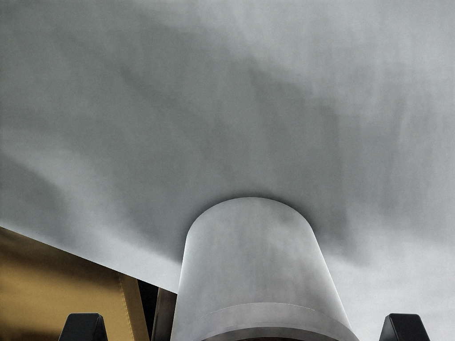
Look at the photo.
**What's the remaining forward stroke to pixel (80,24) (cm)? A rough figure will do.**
2 centimeters

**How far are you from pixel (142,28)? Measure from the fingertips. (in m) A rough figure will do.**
0.07 meters

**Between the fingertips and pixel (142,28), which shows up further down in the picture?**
the fingertips

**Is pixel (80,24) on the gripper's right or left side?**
left

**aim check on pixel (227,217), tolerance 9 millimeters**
no

